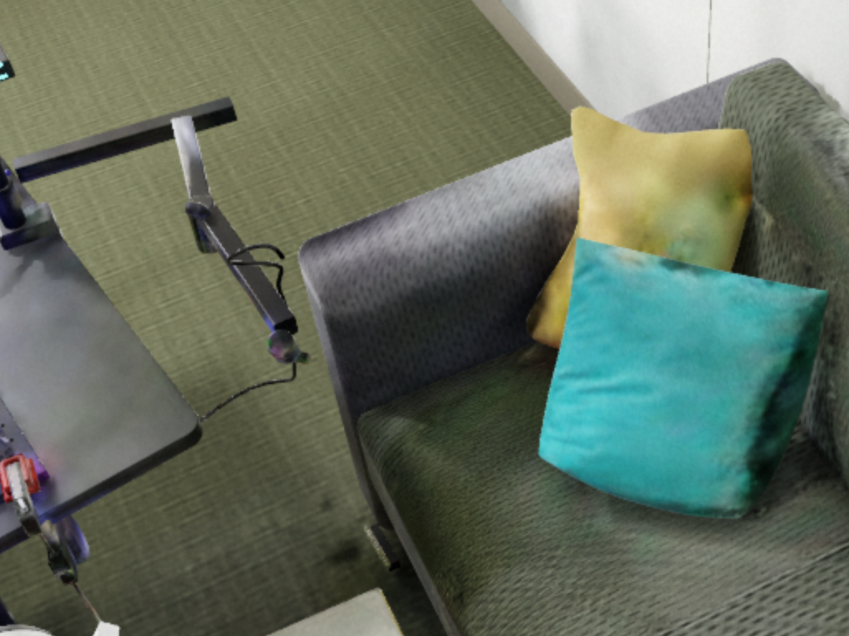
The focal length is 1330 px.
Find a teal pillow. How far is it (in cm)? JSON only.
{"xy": [719, 385], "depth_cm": 159.9}
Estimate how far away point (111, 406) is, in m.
1.452
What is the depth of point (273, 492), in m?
2.281
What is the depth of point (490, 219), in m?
1.768
